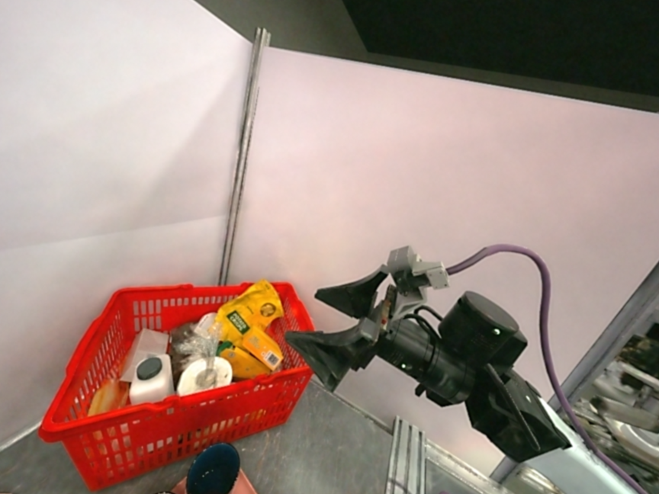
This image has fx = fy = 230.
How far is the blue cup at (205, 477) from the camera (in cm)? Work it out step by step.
Physical span ≈ 8.9 cm
Endpoints: (187, 472), (234, 487)
Span in the image = √((234 - 187)² + (487 - 472)²) = 49 px
Depth = focal length · physical span / span in the image = 230 · 8.9 / 49 = 41.8 cm
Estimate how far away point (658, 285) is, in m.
0.455
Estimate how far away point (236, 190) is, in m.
0.719
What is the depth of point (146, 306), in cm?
58.8
